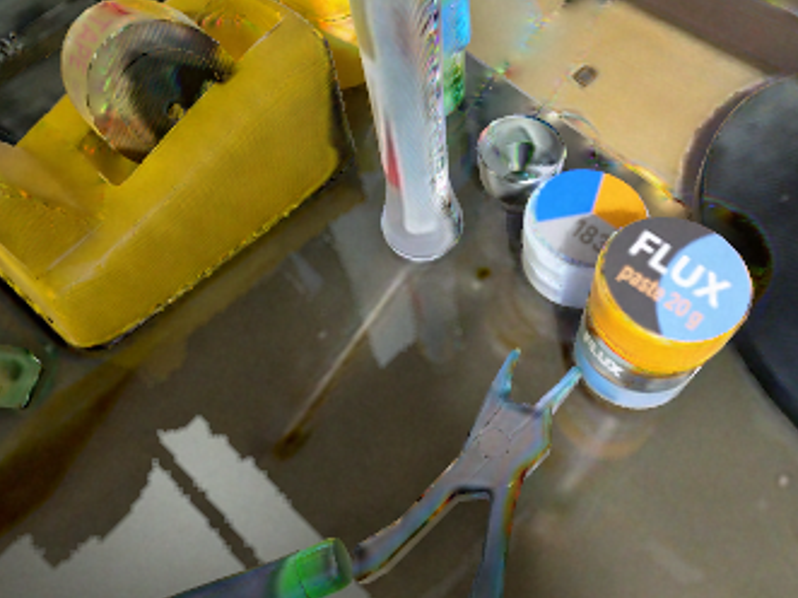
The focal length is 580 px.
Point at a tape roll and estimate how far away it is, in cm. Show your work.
Pixel: (167, 71)
Endpoints: (83, 117), (182, 13)
Size in pixels = √((182 − 83)² + (117 − 13)²) = 144 px
Actual size ≈ 3.7 cm
Depth = focal length × actual size ÷ size in pixels = 580 × 3.7 ÷ 144 = 14.9 cm
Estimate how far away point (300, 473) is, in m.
0.147
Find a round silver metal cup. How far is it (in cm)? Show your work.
Pixel: (509, 138)
Endpoints: (486, 187), (549, 124)
Size in pixels = √((549 − 486)² + (187 − 124)²) = 89 px
Actual size ≈ 2.7 cm
Depth = focal length × actual size ÷ size in pixels = 580 × 2.7 ÷ 89 = 17.6 cm
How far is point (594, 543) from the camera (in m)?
0.141
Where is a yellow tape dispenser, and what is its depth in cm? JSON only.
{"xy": [266, 153], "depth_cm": 16.7}
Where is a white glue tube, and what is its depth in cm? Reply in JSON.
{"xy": [394, 8], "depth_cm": 10.9}
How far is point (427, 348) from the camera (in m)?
0.162
